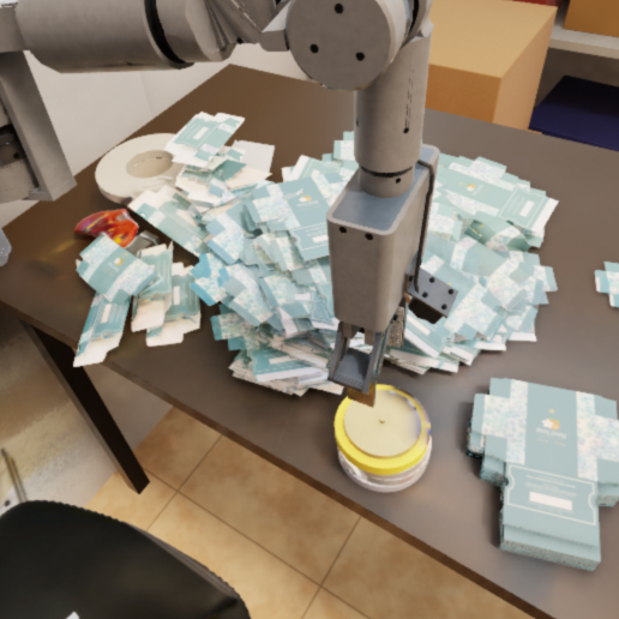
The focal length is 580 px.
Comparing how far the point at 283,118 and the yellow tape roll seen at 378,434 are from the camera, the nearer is the yellow tape roll seen at 378,434.
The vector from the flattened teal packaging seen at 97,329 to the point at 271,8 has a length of 22.2 inches.
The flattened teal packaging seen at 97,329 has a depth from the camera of 29.2 inches.
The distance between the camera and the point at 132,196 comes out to 33.4 inches.
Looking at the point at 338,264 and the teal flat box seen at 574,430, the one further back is the teal flat box seen at 574,430.
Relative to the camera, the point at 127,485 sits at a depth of 56.0 inches.
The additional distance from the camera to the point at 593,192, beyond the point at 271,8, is 24.3 inches.
